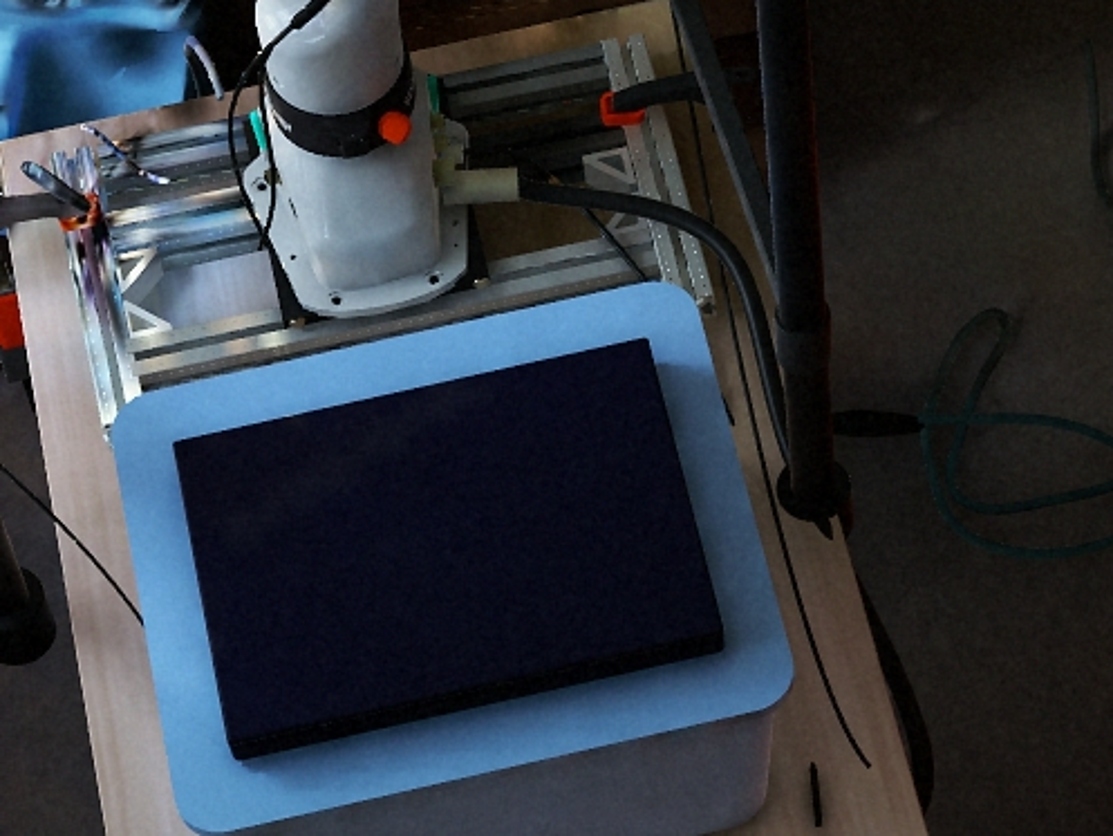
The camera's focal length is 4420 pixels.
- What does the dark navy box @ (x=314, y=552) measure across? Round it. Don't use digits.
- thirty-six centimetres
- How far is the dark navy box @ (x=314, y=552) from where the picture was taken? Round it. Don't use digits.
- three hundred nineteen centimetres
